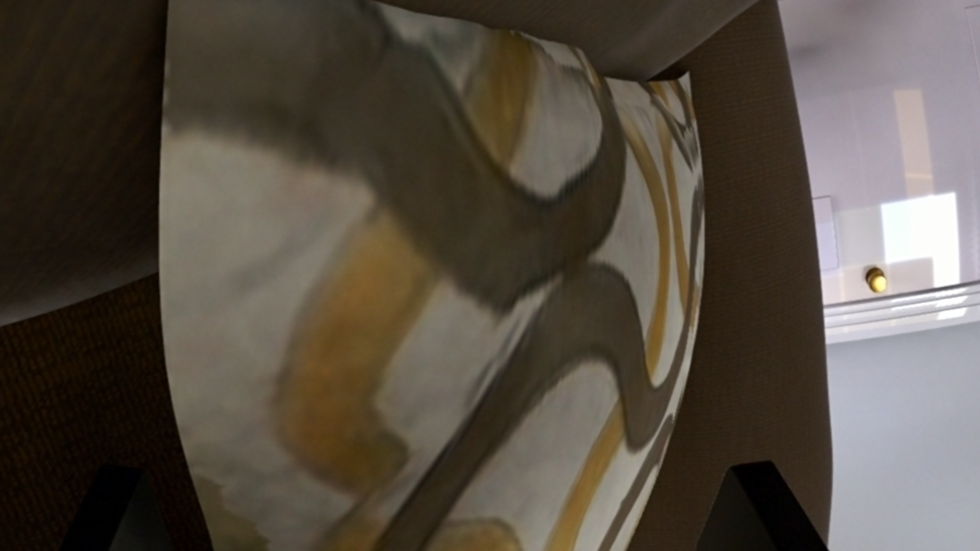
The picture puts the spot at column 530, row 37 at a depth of 0.12 meters.
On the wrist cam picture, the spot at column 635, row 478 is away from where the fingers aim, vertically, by 0.09 meters down.
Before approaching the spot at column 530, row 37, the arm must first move 0.02 meters right and 0.06 meters up.
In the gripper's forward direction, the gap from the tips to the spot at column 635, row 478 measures 0.08 meters.
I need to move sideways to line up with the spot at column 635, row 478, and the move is 0.07 meters right.
